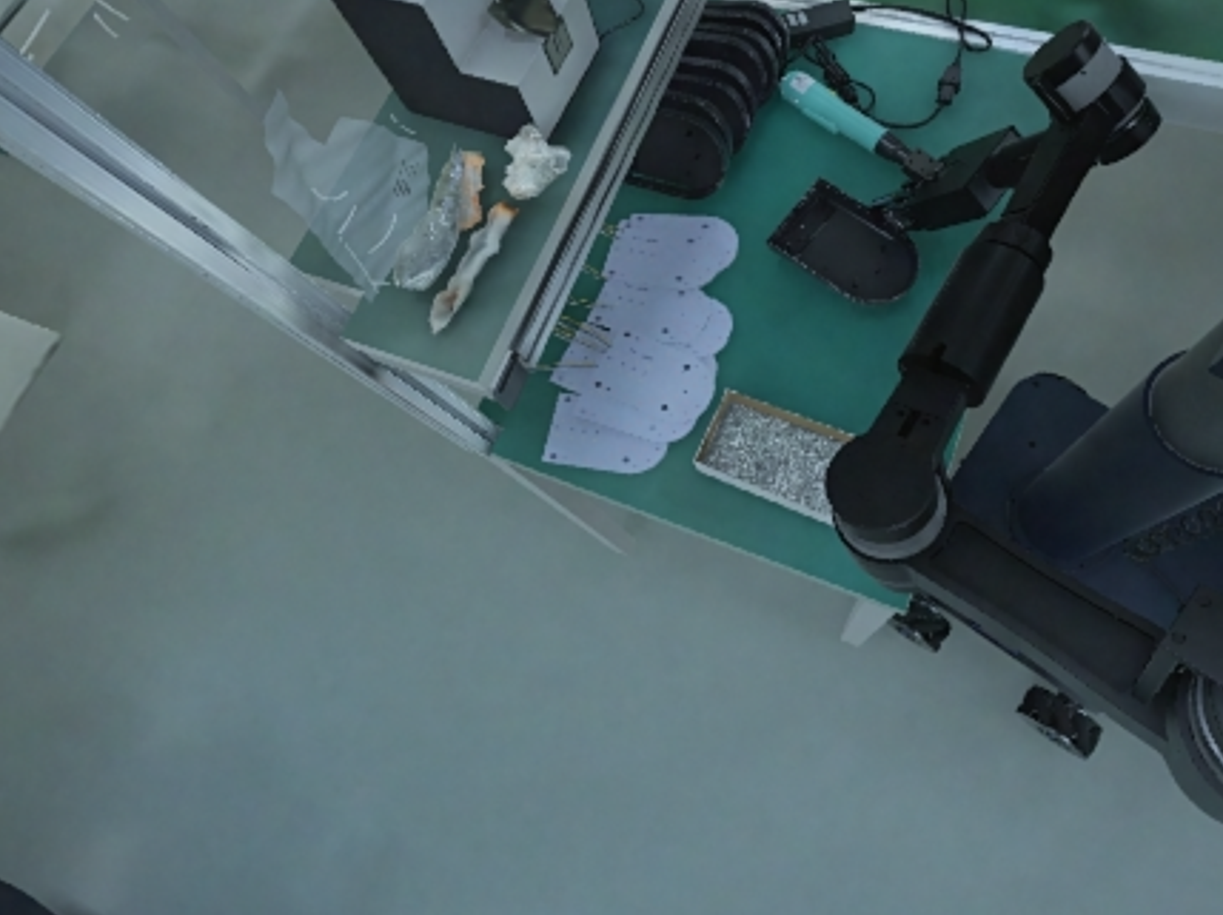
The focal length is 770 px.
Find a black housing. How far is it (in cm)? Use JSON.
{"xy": [828, 215], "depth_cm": 101.4}
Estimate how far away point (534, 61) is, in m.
0.635
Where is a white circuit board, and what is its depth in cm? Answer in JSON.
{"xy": [654, 383], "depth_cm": 97.3}
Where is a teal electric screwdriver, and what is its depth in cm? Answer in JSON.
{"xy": [845, 115], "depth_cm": 104.7}
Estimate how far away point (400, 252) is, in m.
0.625
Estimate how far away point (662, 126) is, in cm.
103.7
